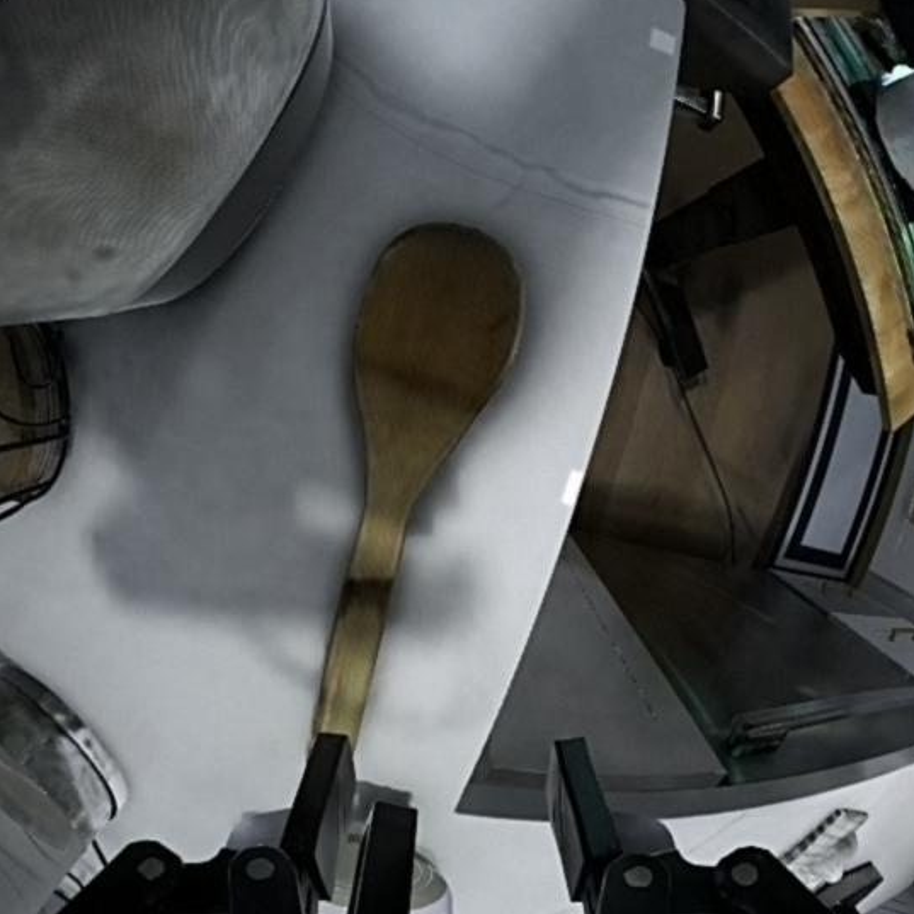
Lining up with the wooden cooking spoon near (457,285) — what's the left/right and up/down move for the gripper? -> right: 0.1 centimeters; up: 12.6 centimeters
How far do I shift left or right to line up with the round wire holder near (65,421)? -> left: 19.2 centimeters
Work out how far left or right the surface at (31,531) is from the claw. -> left: 25.4 centimeters
